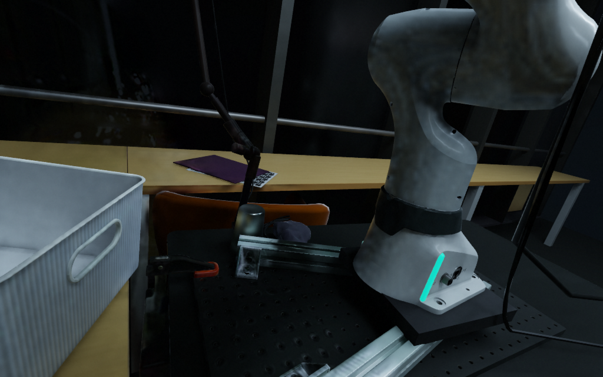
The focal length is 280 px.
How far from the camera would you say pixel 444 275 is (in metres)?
0.41

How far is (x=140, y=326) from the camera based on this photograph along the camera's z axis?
1004 mm

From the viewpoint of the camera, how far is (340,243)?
0.69m

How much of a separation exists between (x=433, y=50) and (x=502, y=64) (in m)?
0.07

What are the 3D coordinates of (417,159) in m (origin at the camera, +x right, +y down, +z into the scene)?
(0.152, -0.038, 0.373)

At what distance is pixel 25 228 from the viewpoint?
47.9cm

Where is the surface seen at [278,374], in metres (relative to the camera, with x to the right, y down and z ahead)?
(-0.026, 0.217, 0.332)

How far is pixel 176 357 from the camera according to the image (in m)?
0.34

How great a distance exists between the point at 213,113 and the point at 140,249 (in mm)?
732

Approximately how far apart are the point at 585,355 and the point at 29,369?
30.45 inches

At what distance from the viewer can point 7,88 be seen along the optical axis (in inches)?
39.65

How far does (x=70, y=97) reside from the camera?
109.7 cm

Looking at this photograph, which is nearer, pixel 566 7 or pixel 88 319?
pixel 566 7

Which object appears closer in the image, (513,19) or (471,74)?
(513,19)

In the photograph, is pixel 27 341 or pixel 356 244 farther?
pixel 356 244

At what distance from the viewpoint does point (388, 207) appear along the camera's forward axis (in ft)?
1.34

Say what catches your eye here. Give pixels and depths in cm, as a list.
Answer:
- purple folder [229, 169]: 111.1 cm

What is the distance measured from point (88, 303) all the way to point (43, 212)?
0.735 ft
